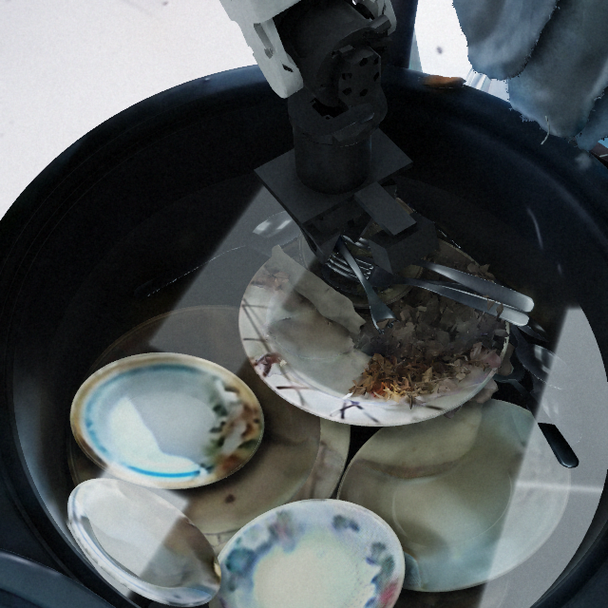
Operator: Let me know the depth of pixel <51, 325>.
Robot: 845 mm
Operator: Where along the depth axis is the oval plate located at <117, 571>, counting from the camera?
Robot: 730 mm
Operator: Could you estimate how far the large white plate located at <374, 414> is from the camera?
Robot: 807 mm
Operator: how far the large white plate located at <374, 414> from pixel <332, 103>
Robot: 235 mm
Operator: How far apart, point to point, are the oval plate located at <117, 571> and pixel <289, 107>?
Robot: 341 mm
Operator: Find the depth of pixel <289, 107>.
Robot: 766 mm
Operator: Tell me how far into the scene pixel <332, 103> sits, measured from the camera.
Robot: 721 mm
